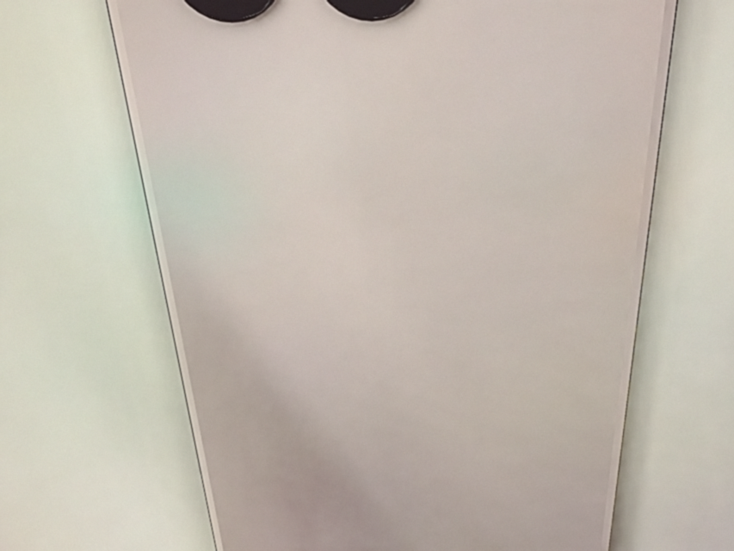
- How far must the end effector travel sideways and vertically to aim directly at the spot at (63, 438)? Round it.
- The move is 7 cm to the left and 5 cm down.
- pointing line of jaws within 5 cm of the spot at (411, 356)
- Yes.
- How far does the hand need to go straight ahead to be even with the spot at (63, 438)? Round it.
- Roughly 5 cm ahead of the tips.
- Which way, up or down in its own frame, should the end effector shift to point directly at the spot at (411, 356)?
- For pointing at the spot at (411, 356), the required vertical shift in the gripper's own frame is down.
